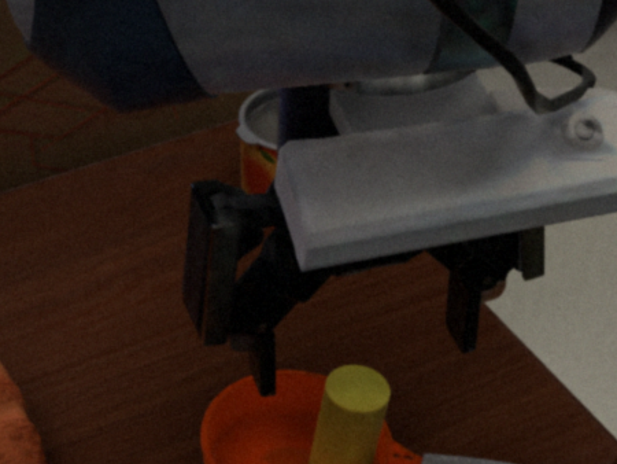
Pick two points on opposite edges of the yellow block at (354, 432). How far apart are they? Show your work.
Physical span ≈ 2.9 cm
Opposite edges: (316, 423), (378, 438)
Span in the image = √((378 − 316)² + (438 − 423)²) = 64 px
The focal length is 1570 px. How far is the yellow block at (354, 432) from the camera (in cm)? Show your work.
Distance from the camera = focal length × physical span ÷ span in the image = 1570 × 2.9 ÷ 64 = 71.1 cm
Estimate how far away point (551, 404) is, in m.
0.798
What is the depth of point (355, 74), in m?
0.439
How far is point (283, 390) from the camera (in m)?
0.763
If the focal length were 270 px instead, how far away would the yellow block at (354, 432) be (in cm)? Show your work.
Distance from the camera = focal length × physical span ÷ span in the image = 270 × 2.9 ÷ 64 = 12.2 cm
